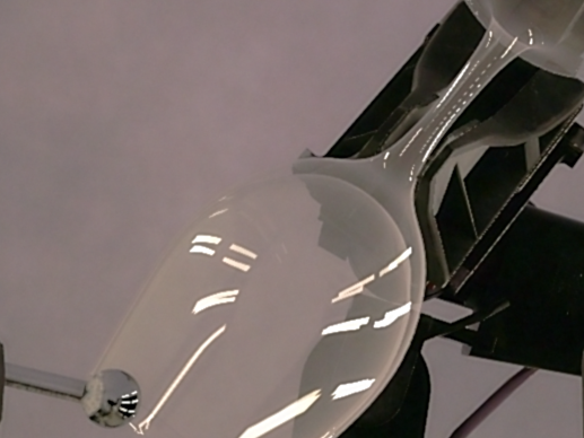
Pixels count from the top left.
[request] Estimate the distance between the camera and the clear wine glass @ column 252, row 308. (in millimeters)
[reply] roughly 334mm
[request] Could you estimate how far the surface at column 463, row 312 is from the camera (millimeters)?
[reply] roughly 846mm
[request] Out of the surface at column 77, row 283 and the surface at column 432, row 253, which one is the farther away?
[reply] the surface at column 77, row 283
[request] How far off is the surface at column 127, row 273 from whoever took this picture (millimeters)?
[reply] roughly 863mm
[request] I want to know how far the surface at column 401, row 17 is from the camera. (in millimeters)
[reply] roughly 860mm
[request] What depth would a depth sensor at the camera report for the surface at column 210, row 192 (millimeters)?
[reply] roughly 862mm
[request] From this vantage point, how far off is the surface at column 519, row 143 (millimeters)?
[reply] roughly 443mm
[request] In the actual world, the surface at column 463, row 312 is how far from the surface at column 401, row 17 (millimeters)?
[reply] roughly 210mm
